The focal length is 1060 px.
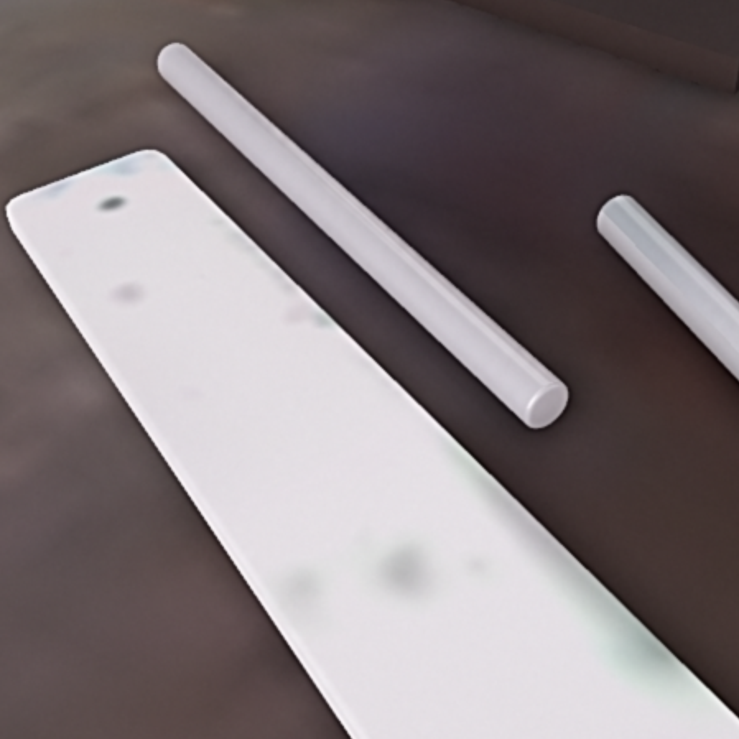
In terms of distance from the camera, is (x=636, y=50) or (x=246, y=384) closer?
(x=246, y=384)

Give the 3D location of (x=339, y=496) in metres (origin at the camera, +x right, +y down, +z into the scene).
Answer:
(-0.005, 0.022, 0.179)

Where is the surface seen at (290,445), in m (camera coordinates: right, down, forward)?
(-0.014, 0.014, 0.189)

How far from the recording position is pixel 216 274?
22.8cm

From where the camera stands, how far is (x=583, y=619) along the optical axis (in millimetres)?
155

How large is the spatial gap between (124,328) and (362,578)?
0.080 m

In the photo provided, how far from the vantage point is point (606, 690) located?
146 millimetres

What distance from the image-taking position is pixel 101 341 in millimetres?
214

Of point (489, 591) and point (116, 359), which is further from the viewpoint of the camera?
point (116, 359)

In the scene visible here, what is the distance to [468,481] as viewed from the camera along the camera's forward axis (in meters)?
0.179

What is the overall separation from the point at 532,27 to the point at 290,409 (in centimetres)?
16.7

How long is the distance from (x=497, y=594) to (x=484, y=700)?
0.019 metres

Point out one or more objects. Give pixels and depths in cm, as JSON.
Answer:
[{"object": "short grey rod", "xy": [728, 328], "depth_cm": 19.9}, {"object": "long grey rod", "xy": [448, 323], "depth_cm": 20.7}, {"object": "white flat bar", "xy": [321, 491], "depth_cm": 18.0}]

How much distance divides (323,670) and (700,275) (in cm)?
11.1

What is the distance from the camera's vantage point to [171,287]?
0.226 meters

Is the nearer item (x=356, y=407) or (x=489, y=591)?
(x=489, y=591)

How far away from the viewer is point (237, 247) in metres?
0.234

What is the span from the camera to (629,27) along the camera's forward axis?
292 millimetres
